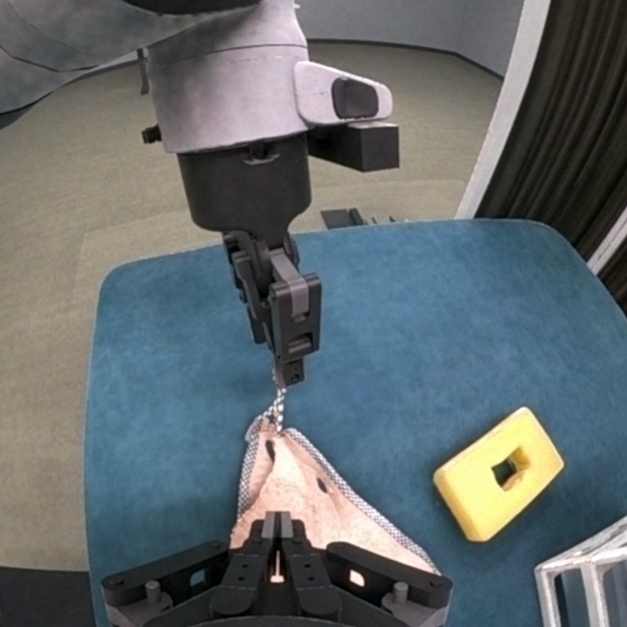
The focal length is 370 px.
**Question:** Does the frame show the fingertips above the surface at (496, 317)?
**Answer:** No.

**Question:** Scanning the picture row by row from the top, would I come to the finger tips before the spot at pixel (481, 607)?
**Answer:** Yes.

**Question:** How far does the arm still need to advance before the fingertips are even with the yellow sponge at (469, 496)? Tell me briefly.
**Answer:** Something like 0.05 meters.

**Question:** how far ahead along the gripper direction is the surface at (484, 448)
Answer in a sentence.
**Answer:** That'd be 0.07 meters.

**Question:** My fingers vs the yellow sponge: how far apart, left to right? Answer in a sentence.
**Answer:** It comes to 0.14 meters to the right.

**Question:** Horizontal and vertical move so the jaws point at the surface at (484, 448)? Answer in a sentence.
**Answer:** Translate 0.16 meters to the right and 0.02 meters up.

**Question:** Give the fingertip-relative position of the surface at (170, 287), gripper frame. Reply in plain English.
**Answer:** 0.12 meters to the left, 0.18 meters up and 0.20 meters forward from the fingertips.

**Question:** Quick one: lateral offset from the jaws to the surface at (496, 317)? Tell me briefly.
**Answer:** About 0.24 meters to the right.

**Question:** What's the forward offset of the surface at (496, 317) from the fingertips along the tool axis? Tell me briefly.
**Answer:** Around 0.17 meters to go.

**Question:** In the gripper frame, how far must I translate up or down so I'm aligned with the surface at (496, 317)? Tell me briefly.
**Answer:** About 0.14 meters up.

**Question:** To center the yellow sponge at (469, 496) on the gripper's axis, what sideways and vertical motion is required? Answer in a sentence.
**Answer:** To line the gripper up with the yellow sponge at (469, 496) in its own frame, it should move 0.14 meters to the right and 0.01 meters down.

